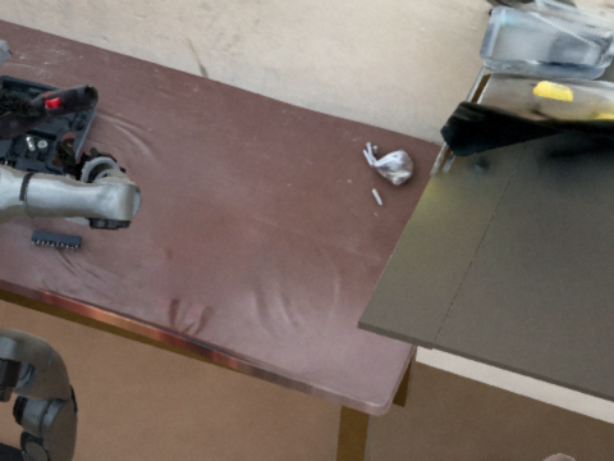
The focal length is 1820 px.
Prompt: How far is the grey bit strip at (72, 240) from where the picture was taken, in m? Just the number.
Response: 2.97

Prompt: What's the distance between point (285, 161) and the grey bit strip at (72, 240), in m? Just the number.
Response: 0.39

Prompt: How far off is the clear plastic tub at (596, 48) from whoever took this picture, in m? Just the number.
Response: 2.86

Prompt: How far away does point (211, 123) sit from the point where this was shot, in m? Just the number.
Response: 3.14

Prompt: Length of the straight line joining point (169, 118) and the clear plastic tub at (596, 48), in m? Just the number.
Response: 0.75

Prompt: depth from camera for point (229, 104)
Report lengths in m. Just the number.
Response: 3.16

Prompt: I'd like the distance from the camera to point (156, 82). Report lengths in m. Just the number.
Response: 3.19

